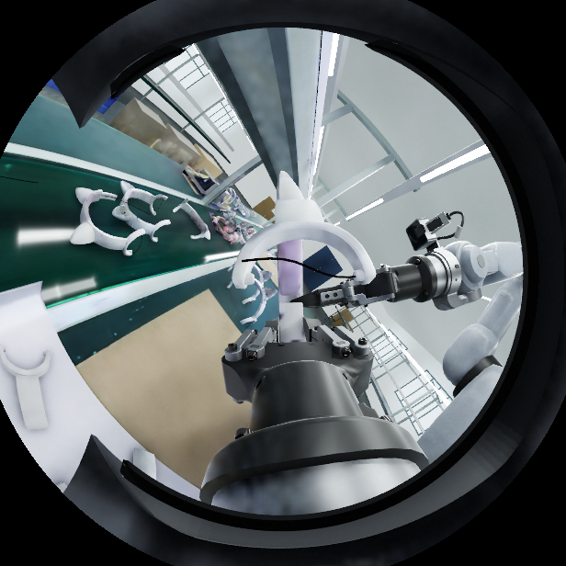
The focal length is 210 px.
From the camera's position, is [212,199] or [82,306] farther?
[212,199]

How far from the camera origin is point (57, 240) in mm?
197

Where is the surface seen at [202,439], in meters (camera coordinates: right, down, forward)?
(-0.127, 0.250, 0.254)

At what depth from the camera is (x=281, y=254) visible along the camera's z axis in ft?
0.772

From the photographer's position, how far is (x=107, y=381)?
7.26 inches

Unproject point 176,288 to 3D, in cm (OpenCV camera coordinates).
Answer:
(-24.8, 1.5, 45.2)

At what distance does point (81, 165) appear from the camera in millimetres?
278

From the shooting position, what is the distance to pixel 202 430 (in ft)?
0.880

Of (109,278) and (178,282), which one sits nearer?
(109,278)

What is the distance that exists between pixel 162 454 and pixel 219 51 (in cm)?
69.2

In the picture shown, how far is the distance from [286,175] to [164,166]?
0.935 metres

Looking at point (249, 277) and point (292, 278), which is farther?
point (292, 278)

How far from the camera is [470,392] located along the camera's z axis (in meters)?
0.246

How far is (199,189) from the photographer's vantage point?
103.5 cm

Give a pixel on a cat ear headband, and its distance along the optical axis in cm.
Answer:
(82, 232), 23.7 cm

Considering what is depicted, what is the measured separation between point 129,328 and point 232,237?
31.36 inches

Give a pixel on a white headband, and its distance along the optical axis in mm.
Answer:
[190,209], 755 mm

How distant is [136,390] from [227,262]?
0.666 m

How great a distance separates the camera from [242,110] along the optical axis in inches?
18.17
